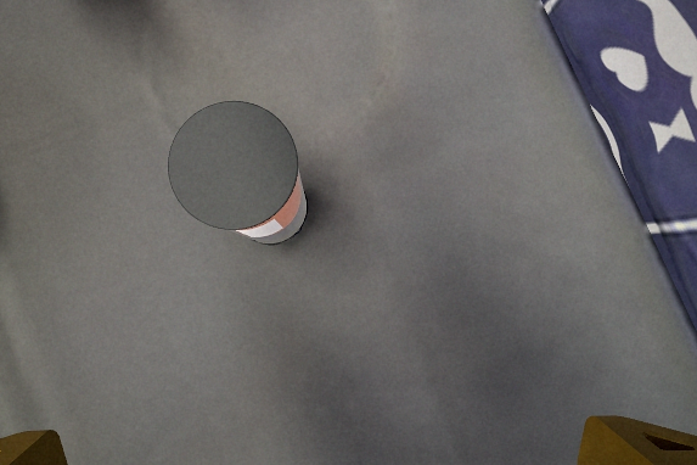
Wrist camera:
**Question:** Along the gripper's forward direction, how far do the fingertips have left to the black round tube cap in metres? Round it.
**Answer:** 0.10 m or so.

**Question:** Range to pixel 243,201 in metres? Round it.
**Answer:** Maybe 0.17 m.

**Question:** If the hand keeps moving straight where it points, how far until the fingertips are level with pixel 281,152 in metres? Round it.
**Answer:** Pixel 281,152: 0.10 m.

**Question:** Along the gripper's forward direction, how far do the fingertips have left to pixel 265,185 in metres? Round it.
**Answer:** Roughly 0.09 m.

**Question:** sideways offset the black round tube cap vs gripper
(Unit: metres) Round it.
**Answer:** I'd say 0.04 m left.

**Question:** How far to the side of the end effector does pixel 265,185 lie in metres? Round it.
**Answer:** 0.02 m left, roughly.

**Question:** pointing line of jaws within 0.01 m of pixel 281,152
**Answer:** No

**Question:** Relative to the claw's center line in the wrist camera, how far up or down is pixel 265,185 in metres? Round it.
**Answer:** Estimate: 0.01 m up.

